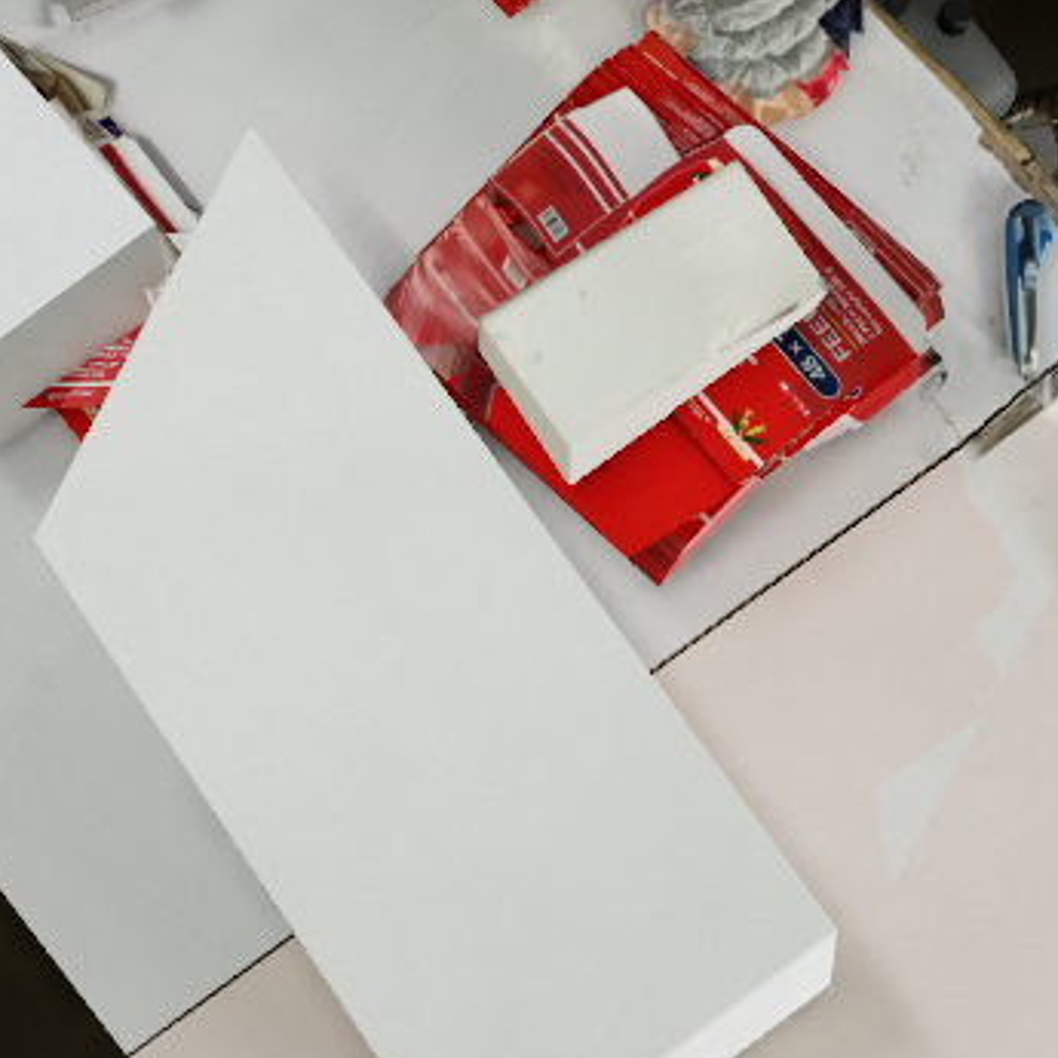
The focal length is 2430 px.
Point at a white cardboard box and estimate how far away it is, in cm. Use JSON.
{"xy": [706, 243], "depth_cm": 188.8}
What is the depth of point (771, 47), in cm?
215.3
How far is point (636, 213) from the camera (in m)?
1.959
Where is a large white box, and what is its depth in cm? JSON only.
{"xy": [243, 504], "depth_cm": 170.5}
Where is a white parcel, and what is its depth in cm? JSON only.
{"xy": [16, 249], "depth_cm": 189.6}
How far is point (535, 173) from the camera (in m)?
1.943
